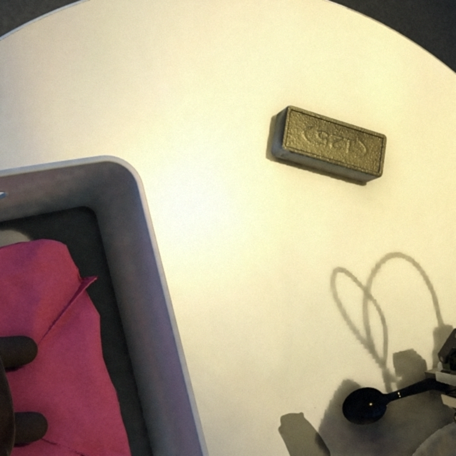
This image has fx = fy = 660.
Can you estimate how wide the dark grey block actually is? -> 5.6 centimetres
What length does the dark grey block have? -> 12.9 centimetres
